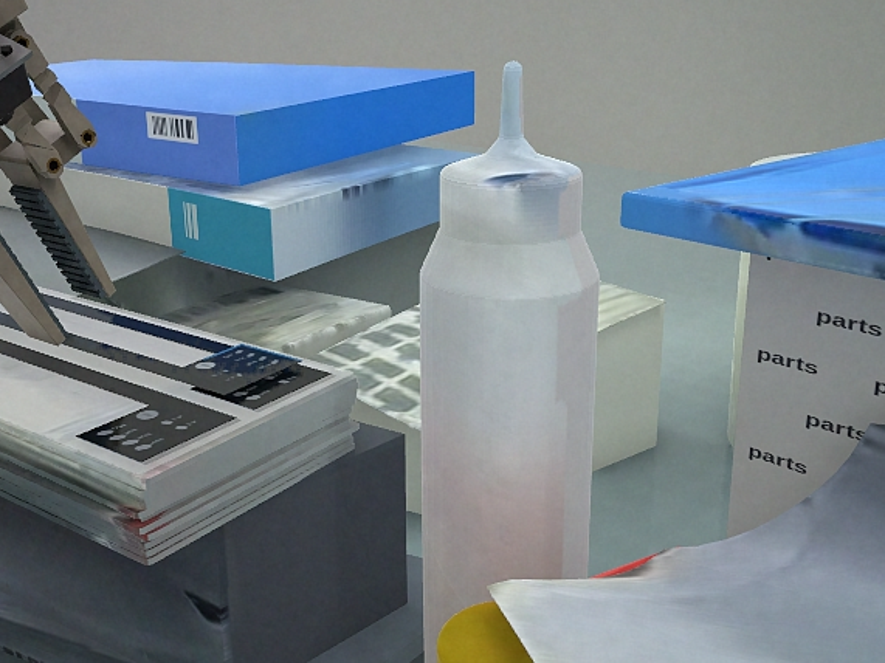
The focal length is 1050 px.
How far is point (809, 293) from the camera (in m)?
0.378
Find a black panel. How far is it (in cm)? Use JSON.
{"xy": [233, 372], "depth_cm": 40.0}
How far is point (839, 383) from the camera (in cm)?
37.8
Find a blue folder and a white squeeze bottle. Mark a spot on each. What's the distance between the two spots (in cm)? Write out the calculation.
Blue folder: pixel (730, 206), depth ≈ 35.6 cm
White squeeze bottle: pixel (485, 358), depth ≈ 34.2 cm
Gap in the image plane ≈ 9.8 cm
Depth gap = 35.6 − 34.2 = 1.4 cm
Distance = √(gap in the image plane² + depth gap²) = √(9.8² + 1.4²) = 9.9 cm
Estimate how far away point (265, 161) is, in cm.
57.9
